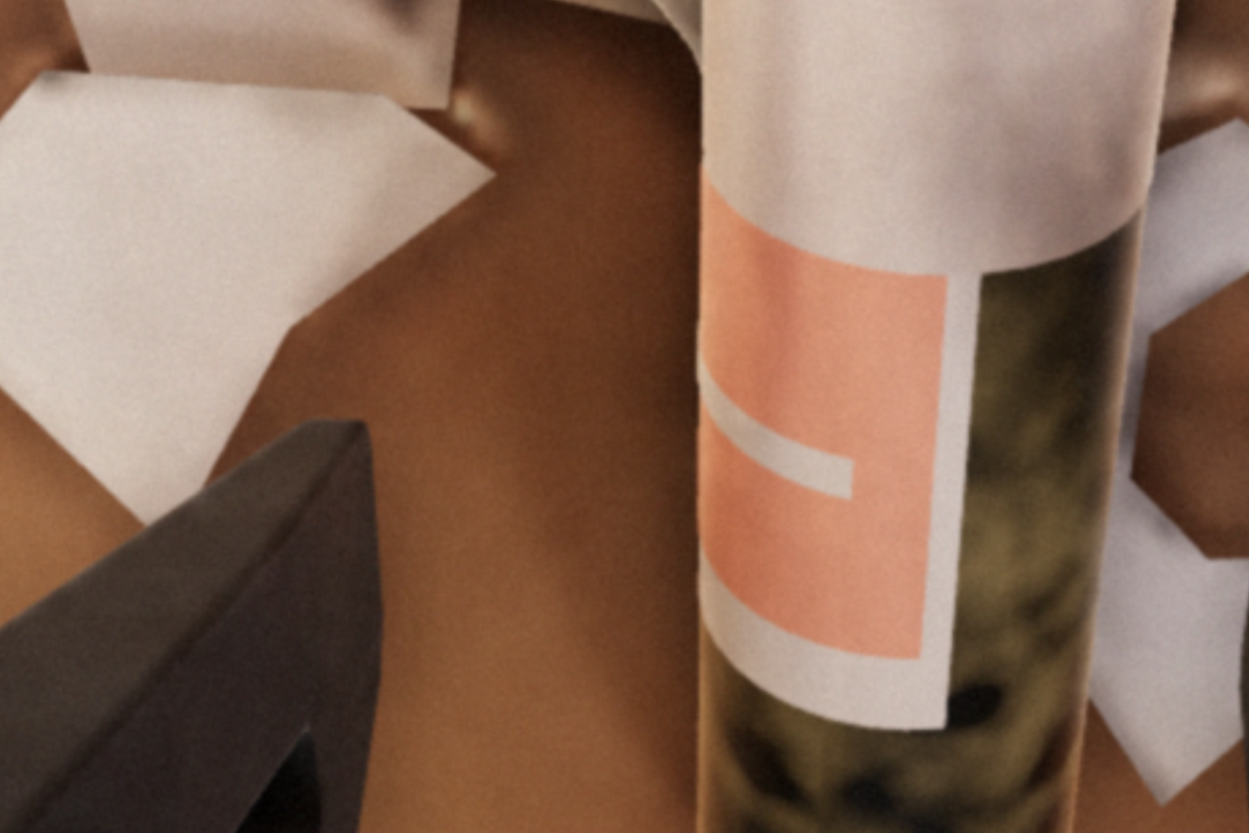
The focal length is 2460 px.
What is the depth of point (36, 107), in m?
0.119
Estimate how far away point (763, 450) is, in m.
0.099
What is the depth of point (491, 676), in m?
0.132
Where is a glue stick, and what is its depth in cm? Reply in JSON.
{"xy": [850, 374], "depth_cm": 9.5}
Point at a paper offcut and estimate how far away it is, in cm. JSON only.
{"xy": [134, 298], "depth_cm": 12.2}
